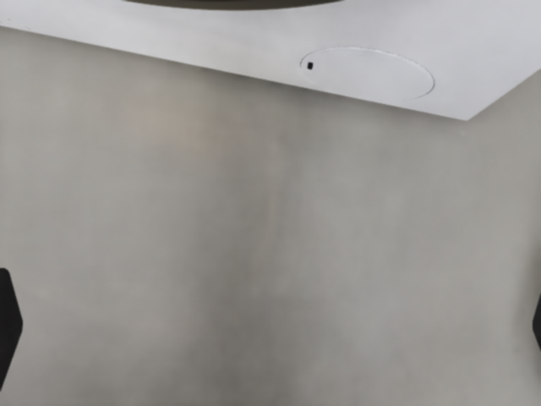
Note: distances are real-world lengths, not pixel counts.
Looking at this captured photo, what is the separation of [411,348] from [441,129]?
0.709 ft

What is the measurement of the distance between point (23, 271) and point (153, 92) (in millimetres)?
215

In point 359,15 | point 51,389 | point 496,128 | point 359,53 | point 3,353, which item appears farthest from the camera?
point 496,128

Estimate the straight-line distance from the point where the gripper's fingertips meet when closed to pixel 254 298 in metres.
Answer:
0.396

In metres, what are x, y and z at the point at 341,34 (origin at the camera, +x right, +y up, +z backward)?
(0.050, 0.117, -0.353)

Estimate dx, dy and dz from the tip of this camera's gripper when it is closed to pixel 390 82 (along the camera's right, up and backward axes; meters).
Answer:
(0.098, 0.117, -0.321)

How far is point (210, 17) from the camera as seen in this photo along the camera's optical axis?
37.1cm

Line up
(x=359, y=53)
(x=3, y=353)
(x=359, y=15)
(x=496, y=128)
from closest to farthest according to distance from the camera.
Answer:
(x=3, y=353)
(x=359, y=15)
(x=359, y=53)
(x=496, y=128)

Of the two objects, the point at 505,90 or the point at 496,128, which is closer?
the point at 505,90

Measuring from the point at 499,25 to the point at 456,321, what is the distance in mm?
286

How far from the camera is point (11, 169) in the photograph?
50.3 cm

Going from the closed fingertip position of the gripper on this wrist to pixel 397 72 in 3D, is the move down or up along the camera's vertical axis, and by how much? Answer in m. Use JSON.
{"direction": "up", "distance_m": 0.119}

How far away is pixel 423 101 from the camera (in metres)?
0.448

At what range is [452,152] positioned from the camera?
50.5 centimetres

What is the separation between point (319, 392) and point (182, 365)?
0.131 metres

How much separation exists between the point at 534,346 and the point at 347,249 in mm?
197

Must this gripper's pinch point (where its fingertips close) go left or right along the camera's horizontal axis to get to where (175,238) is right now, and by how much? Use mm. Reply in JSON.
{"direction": "left", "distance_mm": 94}

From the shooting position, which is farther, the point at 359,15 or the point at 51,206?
the point at 51,206

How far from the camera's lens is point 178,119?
51.0cm

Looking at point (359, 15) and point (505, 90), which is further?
point (505, 90)

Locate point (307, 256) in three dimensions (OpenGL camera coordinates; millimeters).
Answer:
(36, -52, -490)

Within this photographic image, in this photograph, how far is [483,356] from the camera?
0.477 m

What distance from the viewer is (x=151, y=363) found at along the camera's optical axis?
477 millimetres

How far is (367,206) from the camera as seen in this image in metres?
0.497

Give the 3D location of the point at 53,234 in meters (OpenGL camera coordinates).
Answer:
(-0.211, -0.031, -0.494)

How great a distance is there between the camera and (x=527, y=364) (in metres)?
0.476

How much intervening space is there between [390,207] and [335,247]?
0.068 m
